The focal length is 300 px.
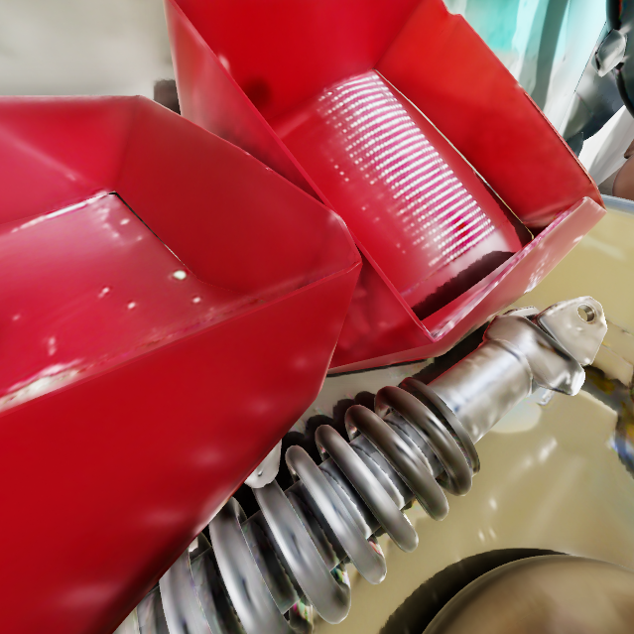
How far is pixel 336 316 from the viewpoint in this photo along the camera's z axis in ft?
0.252

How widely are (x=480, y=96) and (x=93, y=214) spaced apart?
0.681 feet

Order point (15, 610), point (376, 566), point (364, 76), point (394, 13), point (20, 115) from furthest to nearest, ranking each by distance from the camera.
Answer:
point (364, 76) > point (394, 13) > point (20, 115) > point (376, 566) > point (15, 610)

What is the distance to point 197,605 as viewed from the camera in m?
0.090

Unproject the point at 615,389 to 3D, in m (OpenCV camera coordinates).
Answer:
(0.165, 0.037, 0.139)

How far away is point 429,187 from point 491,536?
0.170 m

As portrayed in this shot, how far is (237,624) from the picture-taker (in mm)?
95

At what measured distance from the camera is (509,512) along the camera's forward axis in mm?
123

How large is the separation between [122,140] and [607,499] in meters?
0.260

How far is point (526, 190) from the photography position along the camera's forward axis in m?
0.162

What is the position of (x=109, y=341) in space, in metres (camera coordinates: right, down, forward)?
(-0.063, 0.006, 0.109)

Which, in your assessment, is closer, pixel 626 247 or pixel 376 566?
pixel 376 566

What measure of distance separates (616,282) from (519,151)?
118 mm

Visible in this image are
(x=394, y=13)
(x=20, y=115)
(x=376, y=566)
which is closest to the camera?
(x=376, y=566)

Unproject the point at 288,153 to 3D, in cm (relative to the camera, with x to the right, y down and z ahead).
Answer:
(-0.6, -5.2, 9.0)

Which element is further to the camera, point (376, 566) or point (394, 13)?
point (394, 13)

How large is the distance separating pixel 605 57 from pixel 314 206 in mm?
398

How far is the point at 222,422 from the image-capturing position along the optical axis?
70 mm

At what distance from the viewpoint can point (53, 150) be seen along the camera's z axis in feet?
0.420

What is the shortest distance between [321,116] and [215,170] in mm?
98

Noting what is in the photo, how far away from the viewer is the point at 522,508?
0.122 meters

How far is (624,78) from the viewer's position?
25.7 cm
